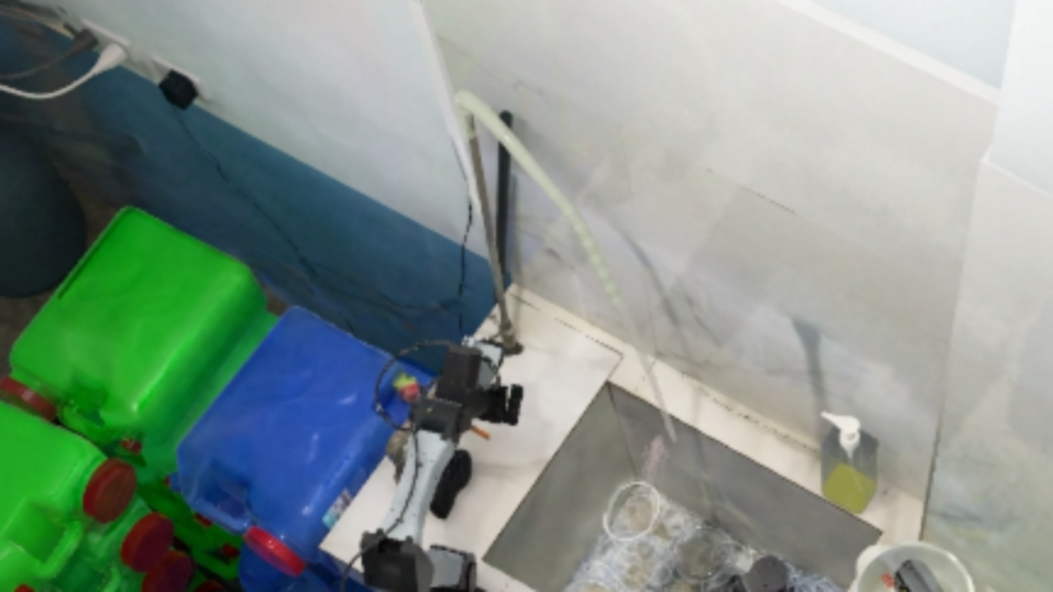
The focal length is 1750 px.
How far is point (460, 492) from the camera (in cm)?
317.7
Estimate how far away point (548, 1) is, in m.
2.376
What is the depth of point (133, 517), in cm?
333.1
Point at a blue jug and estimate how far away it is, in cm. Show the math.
Location: (260, 431)
Opposite edges: (232, 533), (350, 335)
Size in pixels = sqrt((350 - 232)**2 + (533 - 335)**2) = 230 px
Actual size ~ 42.1 cm
Depth = focal length * actual size / size in pixels = 1750 * 42.1 / 230 = 320.3 cm
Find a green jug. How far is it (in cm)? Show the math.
Location: (169, 311)
Opposite edges: (66, 425), (200, 242)
Size in pixels = sqrt((200 - 66)**2 + (425 - 242)**2) = 227 px
Actual size ~ 42.0 cm
Depth = focal length * actual size / size in pixels = 1750 * 42.0 / 227 = 323.8 cm
